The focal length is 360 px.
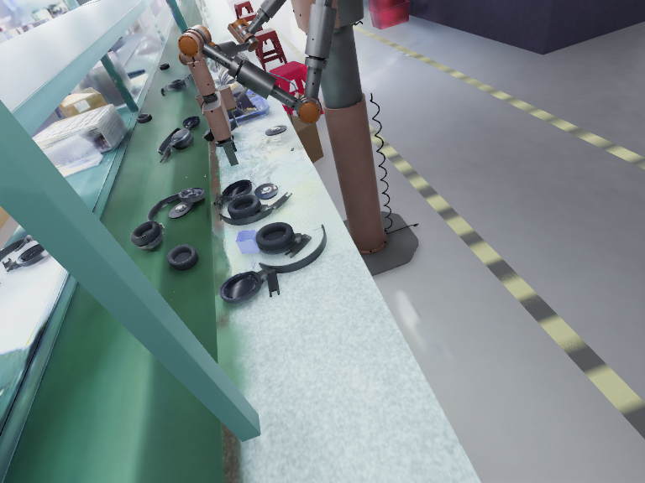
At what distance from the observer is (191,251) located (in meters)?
1.01

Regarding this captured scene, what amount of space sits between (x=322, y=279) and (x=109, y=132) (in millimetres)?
1563

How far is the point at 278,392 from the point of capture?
26.61 inches

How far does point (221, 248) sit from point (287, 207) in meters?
0.24

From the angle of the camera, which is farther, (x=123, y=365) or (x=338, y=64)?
(x=338, y=64)

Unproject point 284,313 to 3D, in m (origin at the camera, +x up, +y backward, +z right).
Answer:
(-0.163, -0.812, -0.087)

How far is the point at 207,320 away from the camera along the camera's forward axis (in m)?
0.85

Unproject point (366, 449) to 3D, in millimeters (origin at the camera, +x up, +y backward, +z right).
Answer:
(-335, -573, 71)

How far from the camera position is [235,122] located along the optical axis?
1.55m

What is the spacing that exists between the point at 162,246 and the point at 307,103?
0.62 meters

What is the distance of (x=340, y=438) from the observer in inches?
23.40

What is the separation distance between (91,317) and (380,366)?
0.77 m

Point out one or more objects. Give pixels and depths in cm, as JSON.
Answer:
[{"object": "black ear cushion", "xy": [180, 257], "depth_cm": 103.8}, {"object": "black headphones", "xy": [147, 231], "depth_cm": 113.7}]

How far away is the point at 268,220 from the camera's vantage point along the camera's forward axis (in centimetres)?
108.8

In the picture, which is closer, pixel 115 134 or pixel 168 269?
pixel 168 269

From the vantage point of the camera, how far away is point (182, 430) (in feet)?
2.18

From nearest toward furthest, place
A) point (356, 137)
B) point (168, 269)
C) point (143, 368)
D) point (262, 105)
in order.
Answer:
point (143, 368)
point (168, 269)
point (356, 137)
point (262, 105)

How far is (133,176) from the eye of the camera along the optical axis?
5.032 feet
